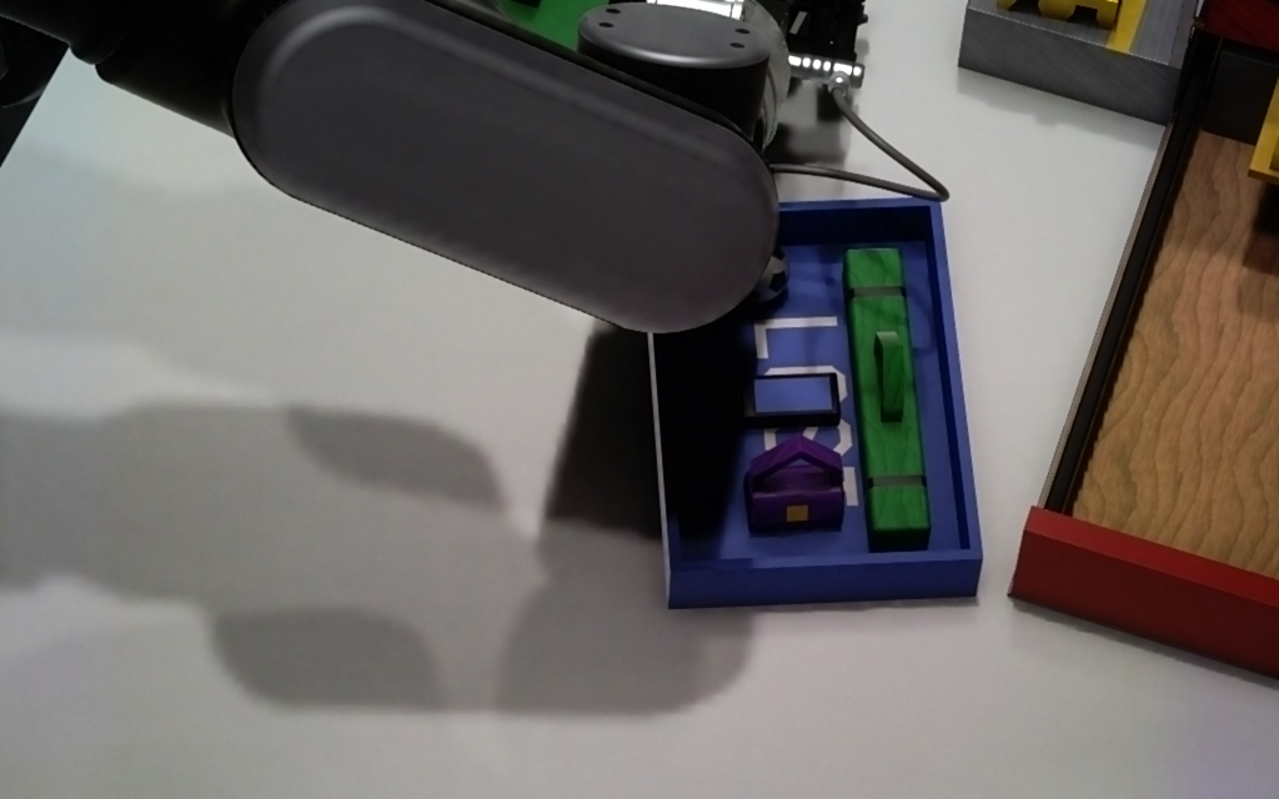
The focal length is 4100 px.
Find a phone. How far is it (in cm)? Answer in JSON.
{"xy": [781, 403], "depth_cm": 140.4}
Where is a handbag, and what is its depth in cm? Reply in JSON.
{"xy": [785, 497], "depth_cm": 137.3}
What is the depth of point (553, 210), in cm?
116.9
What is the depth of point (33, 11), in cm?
115.4
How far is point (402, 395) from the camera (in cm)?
141.7
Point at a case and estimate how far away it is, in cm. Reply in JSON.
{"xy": [891, 447], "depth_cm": 138.4}
